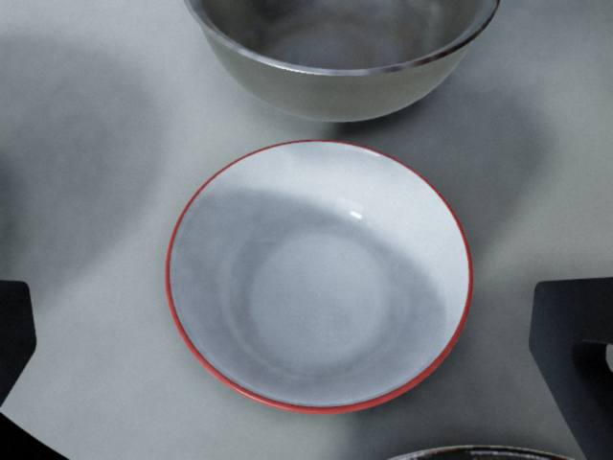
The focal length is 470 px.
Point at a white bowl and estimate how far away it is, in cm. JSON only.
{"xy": [373, 295], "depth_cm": 15.6}
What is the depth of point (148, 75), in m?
0.221
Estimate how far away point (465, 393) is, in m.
0.144
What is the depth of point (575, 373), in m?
0.078
